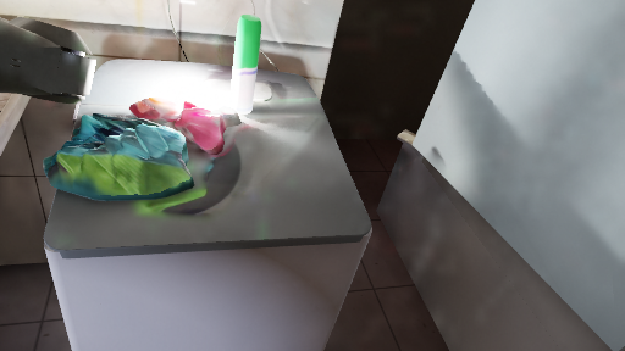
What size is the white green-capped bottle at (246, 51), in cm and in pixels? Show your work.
Actual size: about 24.2 cm
Edges: (240, 114), (250, 14)
Apparent size = sqrt((250 - 240)^2 + (114 - 14)^2) = 100 px
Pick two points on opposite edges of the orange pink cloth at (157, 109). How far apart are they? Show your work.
Actual size: about 11.0 cm
Edges: (134, 102), (180, 117)
Apparent size = sqrt((180 - 134)^2 + (117 - 102)^2) = 48 px
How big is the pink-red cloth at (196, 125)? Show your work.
Actual size: about 10.4 cm
Edges: (179, 118), (223, 137)
Apparent size = sqrt((223 - 179)^2 + (137 - 118)^2) = 48 px
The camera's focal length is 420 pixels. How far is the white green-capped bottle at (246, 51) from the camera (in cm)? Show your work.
Distance = focal length * actual size / apparent size = 420 * 24.2 / 100 = 101.6 cm
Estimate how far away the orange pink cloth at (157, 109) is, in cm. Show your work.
Distance = focal length * actual size / apparent size = 420 * 11.0 / 48 = 96.2 cm
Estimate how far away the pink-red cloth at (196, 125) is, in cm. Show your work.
Distance = focal length * actual size / apparent size = 420 * 10.4 / 48 = 91.0 cm
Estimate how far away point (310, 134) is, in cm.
106.4
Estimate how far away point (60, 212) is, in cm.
72.9
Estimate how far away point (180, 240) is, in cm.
74.1
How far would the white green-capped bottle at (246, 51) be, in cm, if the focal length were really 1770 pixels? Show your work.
Distance = focal length * actual size / apparent size = 1770 * 24.2 / 100 = 428.3 cm
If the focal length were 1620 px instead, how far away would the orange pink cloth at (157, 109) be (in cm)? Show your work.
Distance = focal length * actual size / apparent size = 1620 * 11.0 / 48 = 371.2 cm
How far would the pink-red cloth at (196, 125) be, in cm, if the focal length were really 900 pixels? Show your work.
Distance = focal length * actual size / apparent size = 900 * 10.4 / 48 = 195.0 cm
